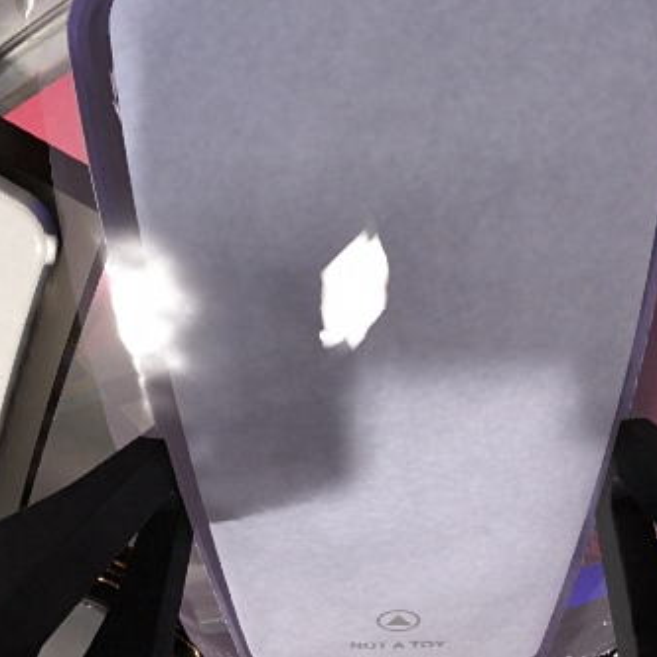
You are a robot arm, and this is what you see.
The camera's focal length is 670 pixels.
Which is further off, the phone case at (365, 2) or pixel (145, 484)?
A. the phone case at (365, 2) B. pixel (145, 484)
B.
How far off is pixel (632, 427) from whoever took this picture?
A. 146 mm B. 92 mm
B.
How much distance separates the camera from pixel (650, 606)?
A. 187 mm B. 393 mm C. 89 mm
C.
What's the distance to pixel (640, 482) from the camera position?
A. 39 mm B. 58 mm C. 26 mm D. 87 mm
D.
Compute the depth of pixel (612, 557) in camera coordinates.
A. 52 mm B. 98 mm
B.
